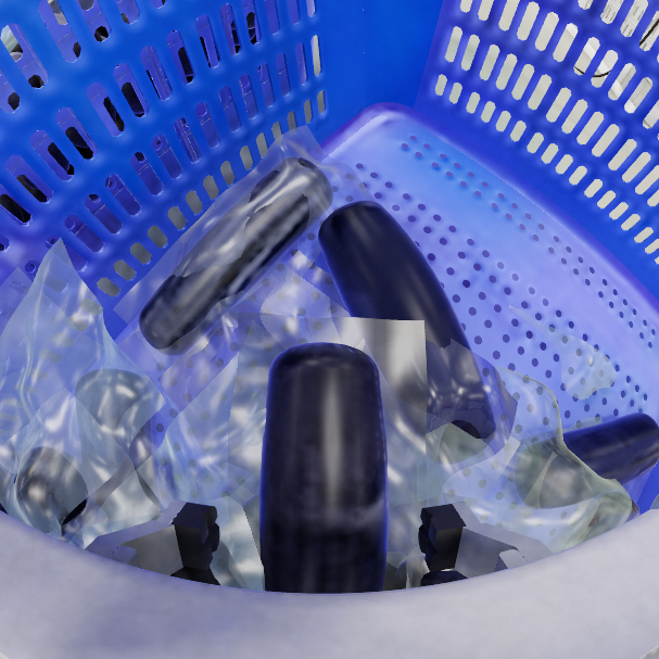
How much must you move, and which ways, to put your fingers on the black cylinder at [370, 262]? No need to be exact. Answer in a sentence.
To touch the black cylinder at [370, 262], the robot must shift its gripper 0.02 metres right, 0.10 metres up and 0.06 metres forward.

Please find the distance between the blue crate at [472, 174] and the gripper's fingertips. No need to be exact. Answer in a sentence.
Right now, the blue crate at [472, 174] is 0.25 metres from the gripper tips.

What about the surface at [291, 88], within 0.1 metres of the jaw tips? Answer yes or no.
No

